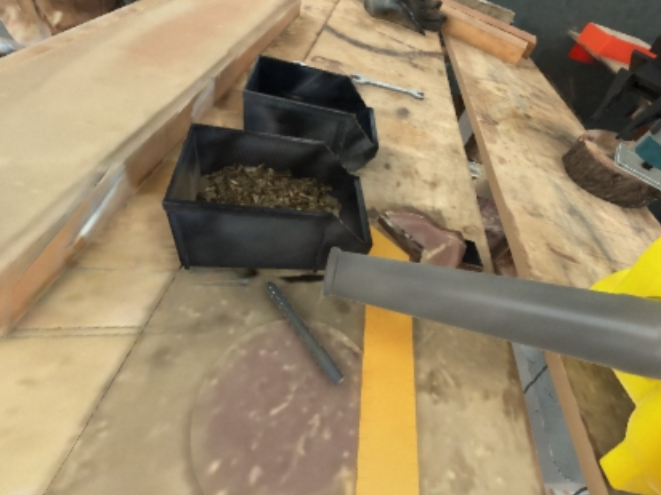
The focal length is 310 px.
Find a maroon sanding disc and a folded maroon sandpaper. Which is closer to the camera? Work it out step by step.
Maroon sanding disc: at (246, 414), depth ≈ 19.4 cm
Folded maroon sandpaper: at (417, 228), depth ≈ 32.0 cm
Compare the depths: 19.4 < 32.0
Closer to the camera: maroon sanding disc
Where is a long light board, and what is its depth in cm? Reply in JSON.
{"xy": [79, 151], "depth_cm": 23.8}
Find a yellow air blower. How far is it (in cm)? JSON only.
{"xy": [660, 334], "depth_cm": 13.9}
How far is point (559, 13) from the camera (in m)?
1.46
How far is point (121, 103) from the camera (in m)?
0.28
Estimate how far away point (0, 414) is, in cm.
16.8
